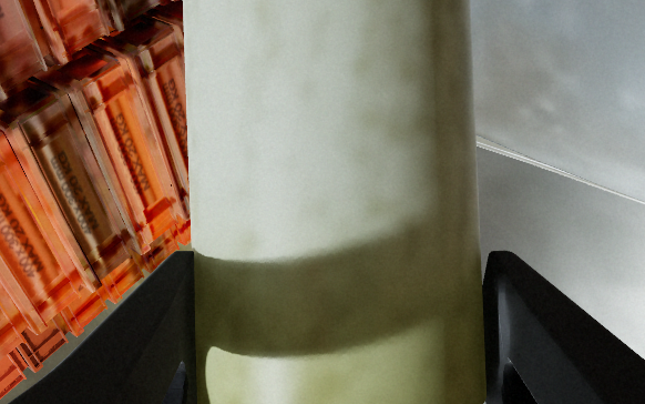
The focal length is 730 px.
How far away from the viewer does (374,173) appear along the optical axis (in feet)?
0.275

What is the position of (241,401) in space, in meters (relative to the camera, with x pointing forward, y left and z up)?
(0.087, 0.010, -0.024)

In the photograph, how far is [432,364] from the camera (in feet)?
0.283

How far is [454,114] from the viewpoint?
90mm

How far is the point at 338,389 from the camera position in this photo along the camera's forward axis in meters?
0.083

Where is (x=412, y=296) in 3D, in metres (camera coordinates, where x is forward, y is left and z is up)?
(0.085, -0.010, -0.011)

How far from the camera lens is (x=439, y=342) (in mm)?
87

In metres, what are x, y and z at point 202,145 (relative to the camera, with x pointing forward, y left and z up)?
(0.092, 0.015, 0.007)

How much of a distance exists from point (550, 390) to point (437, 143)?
0.031m

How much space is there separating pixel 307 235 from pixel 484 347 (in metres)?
0.034

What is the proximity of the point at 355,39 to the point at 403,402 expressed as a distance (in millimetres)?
42

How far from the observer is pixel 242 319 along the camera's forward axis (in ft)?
0.285

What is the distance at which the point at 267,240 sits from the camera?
85mm

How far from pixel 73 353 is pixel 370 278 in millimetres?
33

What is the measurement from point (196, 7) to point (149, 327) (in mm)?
42

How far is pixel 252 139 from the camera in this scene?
8.6cm

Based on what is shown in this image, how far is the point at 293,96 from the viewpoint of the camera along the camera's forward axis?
0.084 m
